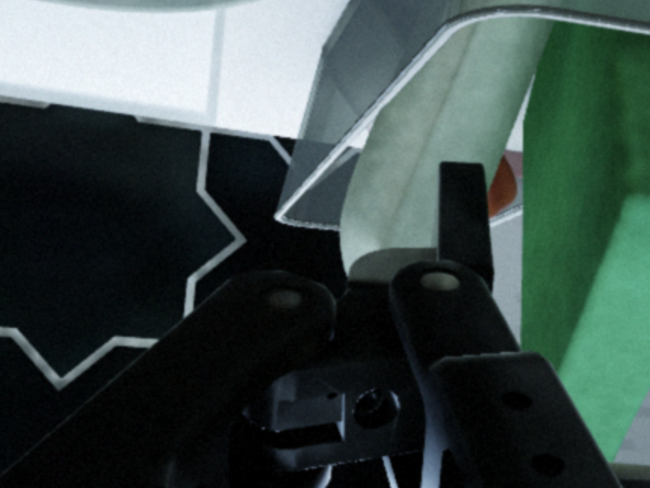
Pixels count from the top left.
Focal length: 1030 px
[request] what is distance of the spot at 416,280 to the camera
[reply] 122 millimeters.
[request] What's nearer the camera in this picture, the spot at 408,315 or the spot at 212,209?
[reply] The spot at 408,315.
[request] What's the distance from my viewpoint to the spot at 549,369?
[reply] 99 millimeters.
[request] I'd like the distance from the camera to the spot at 647,154.
[reply] 147 millimeters.
[request] Estimate the true distance between the spot at 549,369 and the spot at 647,154.
[reply] 60 millimeters.
[request] Where along the depth axis is the spot at 266,242, counting from the camera?
[reply] 503 millimeters.
